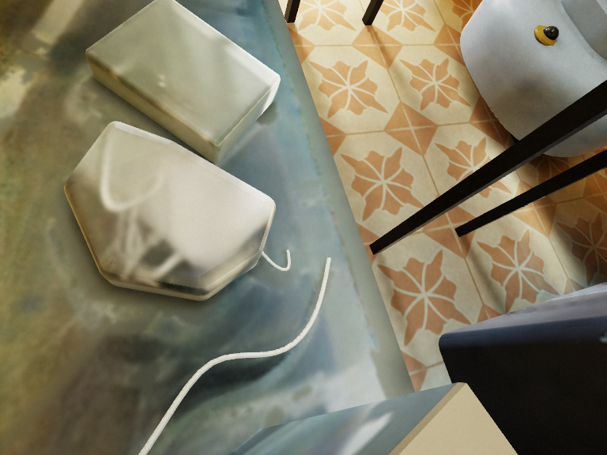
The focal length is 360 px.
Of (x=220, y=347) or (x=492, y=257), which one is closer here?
(x=220, y=347)

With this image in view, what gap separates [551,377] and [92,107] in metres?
0.743

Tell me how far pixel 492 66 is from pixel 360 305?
0.945 metres

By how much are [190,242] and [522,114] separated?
1018mm

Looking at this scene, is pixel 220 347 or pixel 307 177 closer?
pixel 220 347

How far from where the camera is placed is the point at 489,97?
1.040 metres

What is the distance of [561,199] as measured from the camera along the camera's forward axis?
109.1 centimetres

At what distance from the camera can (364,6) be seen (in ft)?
3.820

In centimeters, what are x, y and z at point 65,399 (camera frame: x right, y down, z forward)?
(-19.2, 13.9, 28.9)

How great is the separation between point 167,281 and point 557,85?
3.386ft

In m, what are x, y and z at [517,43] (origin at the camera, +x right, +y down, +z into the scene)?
(0.557, -0.481, 0.930)

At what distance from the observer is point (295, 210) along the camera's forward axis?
1.306 ft

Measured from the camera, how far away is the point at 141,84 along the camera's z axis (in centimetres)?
36.1

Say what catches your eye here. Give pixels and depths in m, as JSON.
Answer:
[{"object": "white power adapter", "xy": [186, 233], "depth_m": 0.313}, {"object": "grey box", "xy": [206, 68], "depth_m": 0.388}]

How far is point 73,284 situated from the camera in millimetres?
318

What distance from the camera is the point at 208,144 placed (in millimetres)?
366

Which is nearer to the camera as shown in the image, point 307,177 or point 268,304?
point 268,304

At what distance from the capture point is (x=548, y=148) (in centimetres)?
43.7
